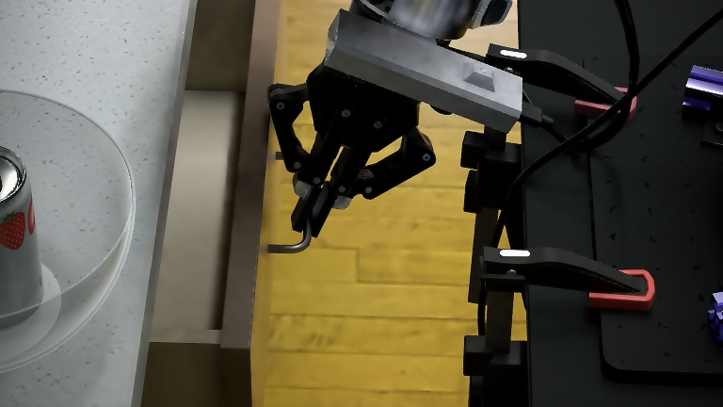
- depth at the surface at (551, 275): 1.20 m
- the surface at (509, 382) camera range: 1.25 m
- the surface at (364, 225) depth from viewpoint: 2.49 m
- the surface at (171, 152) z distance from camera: 1.32 m
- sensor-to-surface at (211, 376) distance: 1.28 m
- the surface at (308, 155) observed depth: 1.40 m
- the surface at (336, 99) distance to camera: 1.37 m
